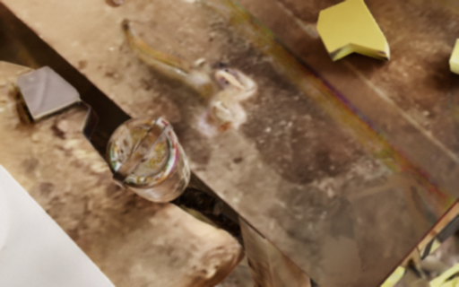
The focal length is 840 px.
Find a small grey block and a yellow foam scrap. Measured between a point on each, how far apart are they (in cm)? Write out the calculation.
Small grey block: at (50, 100), depth ≈ 116.2 cm
Yellow foam scrap: at (346, 17), depth ≈ 104.3 cm
Gap across the image ≈ 40.3 cm
Depth gap = 116.2 − 104.3 = 11.9 cm
Straight-line distance = √(gap across the image² + depth gap²) = √(40.3² + 11.9²) = 42.0 cm
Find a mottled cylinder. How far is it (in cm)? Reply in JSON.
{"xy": [157, 171], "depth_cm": 92.2}
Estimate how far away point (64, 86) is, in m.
1.169
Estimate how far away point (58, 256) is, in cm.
101.1
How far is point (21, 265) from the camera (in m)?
1.023
